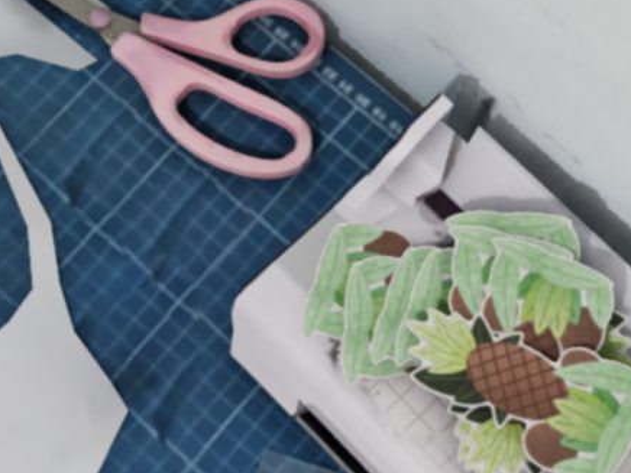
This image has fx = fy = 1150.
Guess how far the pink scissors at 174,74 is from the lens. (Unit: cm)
52 centimeters
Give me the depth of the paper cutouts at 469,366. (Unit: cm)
42 centimeters
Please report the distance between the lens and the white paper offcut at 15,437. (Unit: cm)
49 centimeters
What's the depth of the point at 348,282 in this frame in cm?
44 centimeters
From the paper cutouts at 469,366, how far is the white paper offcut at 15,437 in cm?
20 centimeters
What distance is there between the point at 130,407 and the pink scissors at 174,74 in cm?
15 centimeters
